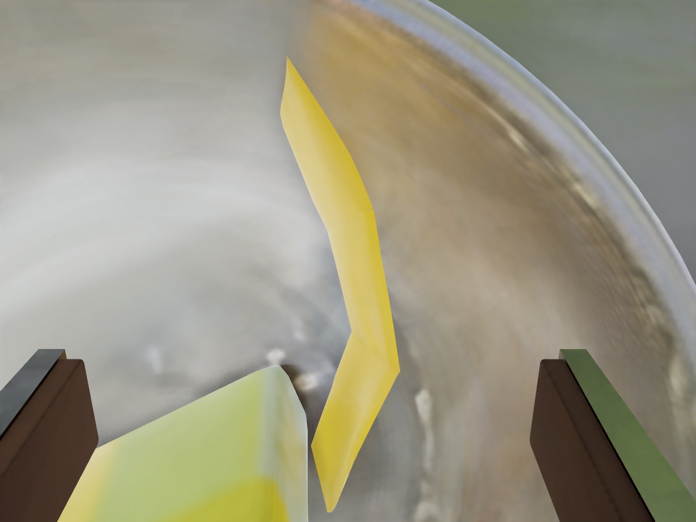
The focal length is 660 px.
Query: what is distance between the spot at pixel (587, 54) and the spot at pixel (421, 327)
a. 173 millimeters
b. 88 millimeters
c. 63 millimeters
d. 124 millimeters
Result: d.
Query: How far does the camera sit from the spot at pixel (587, 54)?
a. 254 millimeters
b. 125 millimeters
Result: a.
Query: Pick the nearer of the spot at pixel (415, 406) and the spot at pixel (686, 396).
a. the spot at pixel (415, 406)
b. the spot at pixel (686, 396)
Result: b.
Query: Need to know the nearer one: the spot at pixel (328, 418) or the spot at pixel (507, 505).
a. the spot at pixel (507, 505)
b. the spot at pixel (328, 418)
Result: b.
